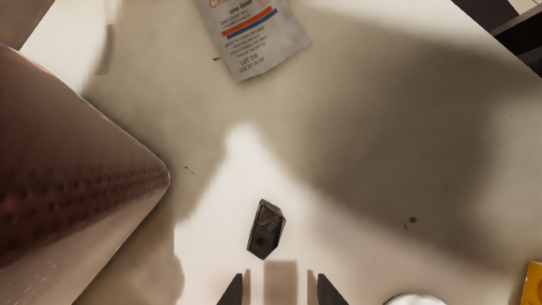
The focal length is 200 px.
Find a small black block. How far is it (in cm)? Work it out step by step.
Location: (263, 246)
Edges: (257, 257), (275, 205)
Apparent size = sqrt((275 - 257)^2 + (257 - 205)^2) = 55 px
Actual size ≈ 4.1 cm
Distance from the camera = focal length * actual size / apparent size = 200 * 4.1 / 55 = 14.9 cm
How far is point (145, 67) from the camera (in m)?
0.16
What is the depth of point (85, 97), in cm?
16.6
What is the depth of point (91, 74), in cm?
16.5
